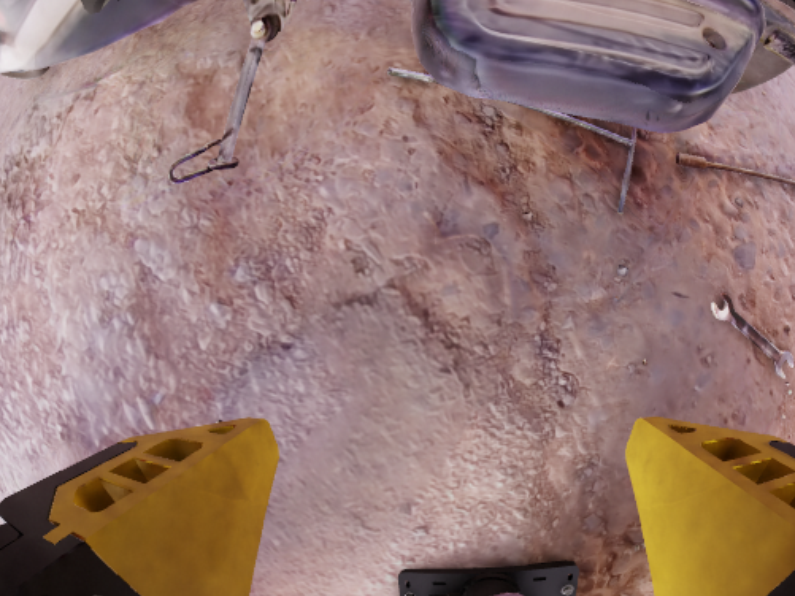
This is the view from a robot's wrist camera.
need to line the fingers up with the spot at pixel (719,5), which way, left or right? right
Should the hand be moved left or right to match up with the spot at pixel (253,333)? left
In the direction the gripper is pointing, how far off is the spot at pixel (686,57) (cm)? 10.1 centimetres
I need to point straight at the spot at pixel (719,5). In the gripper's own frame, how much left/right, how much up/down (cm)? right by 13.8 centimetres / up by 15.6 centimetres
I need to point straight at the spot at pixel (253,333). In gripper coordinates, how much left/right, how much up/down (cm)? left by 21.8 centimetres / down by 12.4 centimetres
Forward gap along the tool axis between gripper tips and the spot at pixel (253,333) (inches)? 10.6 inches
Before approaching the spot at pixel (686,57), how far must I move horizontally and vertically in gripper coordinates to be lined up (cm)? right by 10.7 centimetres / up by 11.6 centimetres
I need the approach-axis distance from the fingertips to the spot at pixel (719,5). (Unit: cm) 11.4 centimetres
